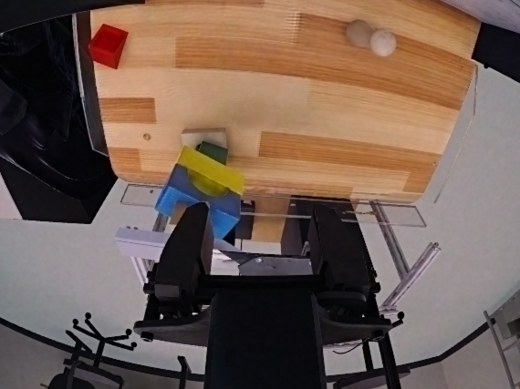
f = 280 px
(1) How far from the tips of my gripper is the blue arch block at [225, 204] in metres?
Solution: 0.072
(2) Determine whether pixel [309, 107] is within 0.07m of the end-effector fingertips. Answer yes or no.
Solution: No
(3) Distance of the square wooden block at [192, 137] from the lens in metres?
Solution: 0.264
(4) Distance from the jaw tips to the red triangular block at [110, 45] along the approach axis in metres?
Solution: 0.134
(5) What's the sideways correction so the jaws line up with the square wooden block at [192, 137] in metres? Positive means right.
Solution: -0.066
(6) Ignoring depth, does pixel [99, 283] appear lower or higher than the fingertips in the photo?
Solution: Lower
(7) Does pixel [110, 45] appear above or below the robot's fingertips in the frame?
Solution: Above
